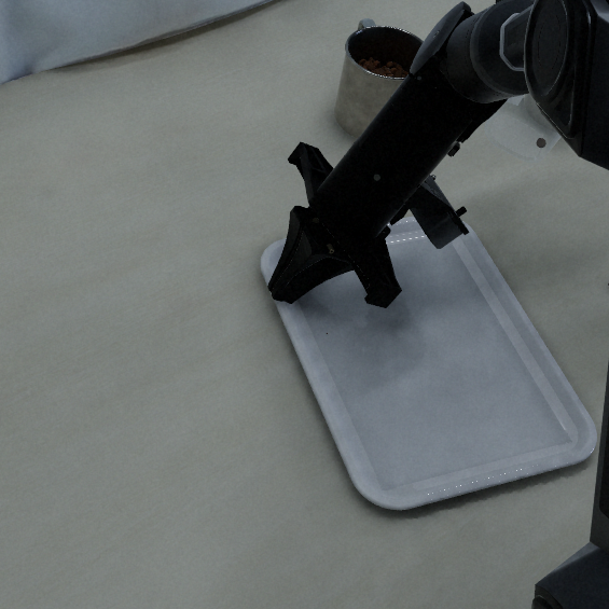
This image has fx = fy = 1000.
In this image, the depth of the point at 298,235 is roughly 754 millimetres.
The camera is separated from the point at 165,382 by 740 millimetres.
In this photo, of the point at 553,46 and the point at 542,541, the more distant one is the point at 542,541.
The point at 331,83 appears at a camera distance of 1000 millimetres.
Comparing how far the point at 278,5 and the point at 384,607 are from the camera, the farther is the point at 278,5.
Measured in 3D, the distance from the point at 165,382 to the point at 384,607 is 227 millimetres.
